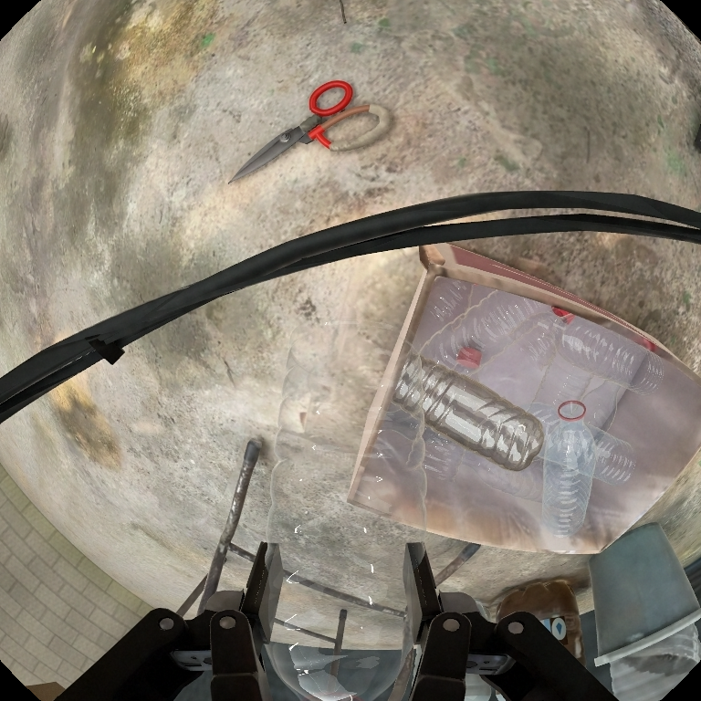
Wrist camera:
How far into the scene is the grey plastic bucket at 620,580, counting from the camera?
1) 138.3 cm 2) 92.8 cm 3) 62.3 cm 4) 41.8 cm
4)
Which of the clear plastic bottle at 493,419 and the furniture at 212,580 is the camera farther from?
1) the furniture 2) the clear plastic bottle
1)
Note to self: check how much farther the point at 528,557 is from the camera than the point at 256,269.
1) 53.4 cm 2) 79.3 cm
1)
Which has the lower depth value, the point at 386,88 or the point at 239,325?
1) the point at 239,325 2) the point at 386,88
2)
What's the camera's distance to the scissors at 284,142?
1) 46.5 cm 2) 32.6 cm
2)
